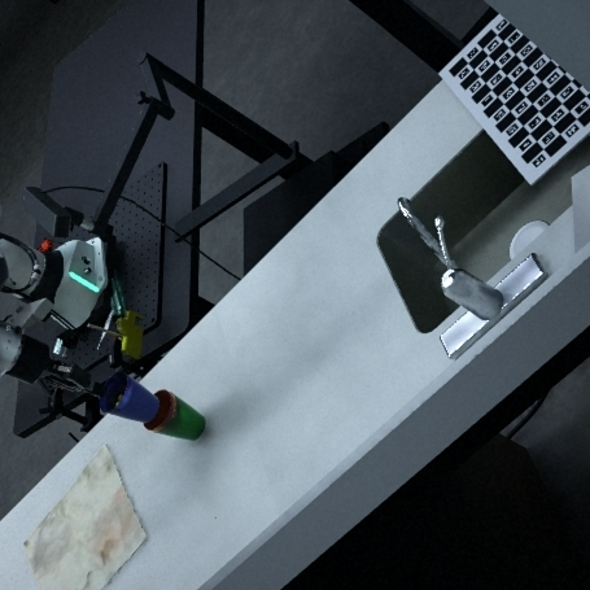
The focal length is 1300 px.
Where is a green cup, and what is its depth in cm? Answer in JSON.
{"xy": [182, 420], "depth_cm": 232.0}
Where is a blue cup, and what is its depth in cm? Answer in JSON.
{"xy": [123, 384], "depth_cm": 230.5}
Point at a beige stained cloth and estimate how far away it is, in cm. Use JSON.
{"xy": [70, 546], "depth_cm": 252.2}
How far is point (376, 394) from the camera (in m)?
2.069
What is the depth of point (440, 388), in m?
1.828
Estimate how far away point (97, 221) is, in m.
2.236
